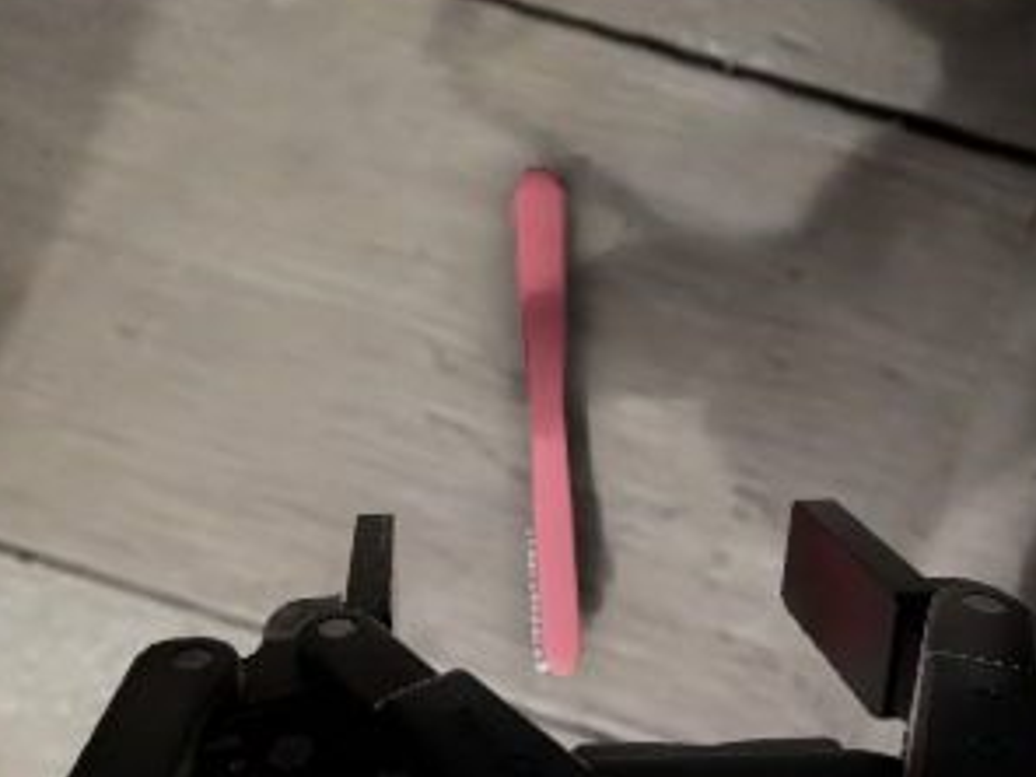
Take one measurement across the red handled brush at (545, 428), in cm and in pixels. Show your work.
Physical size ≈ 12.8 cm
Edge pixels: (537, 168), (554, 671)
Size in the image = √((554 - 537)² + (671 - 168)²) = 503 px
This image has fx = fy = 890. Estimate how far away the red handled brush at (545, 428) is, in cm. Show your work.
Distance from the camera = focal length · physical size / size in the image = 890 · 12.8 / 503 = 22.6 cm
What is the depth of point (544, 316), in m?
0.228
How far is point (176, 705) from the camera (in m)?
0.104
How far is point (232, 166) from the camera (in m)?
0.242
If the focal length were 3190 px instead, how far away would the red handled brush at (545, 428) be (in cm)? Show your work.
Distance from the camera = focal length · physical size / size in the image = 3190 · 12.8 / 503 = 81.2 cm
